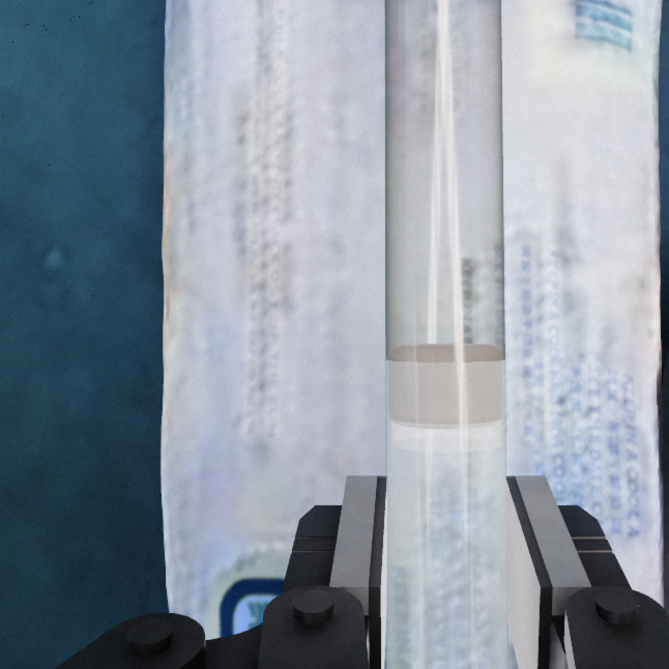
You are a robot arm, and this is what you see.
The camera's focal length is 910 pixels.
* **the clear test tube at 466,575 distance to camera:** 14 centimetres
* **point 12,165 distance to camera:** 26 centimetres
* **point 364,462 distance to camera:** 20 centimetres
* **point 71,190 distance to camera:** 26 centimetres
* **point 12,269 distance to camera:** 26 centimetres
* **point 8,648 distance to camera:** 26 centimetres
